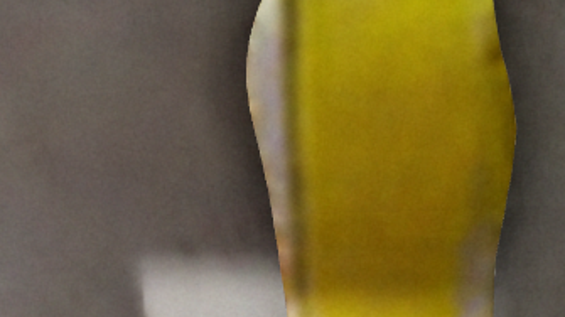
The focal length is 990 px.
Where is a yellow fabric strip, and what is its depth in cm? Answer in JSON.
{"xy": [393, 95], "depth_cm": 8.9}
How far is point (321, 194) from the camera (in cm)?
9.6
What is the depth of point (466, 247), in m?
0.099
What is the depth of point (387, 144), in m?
0.092
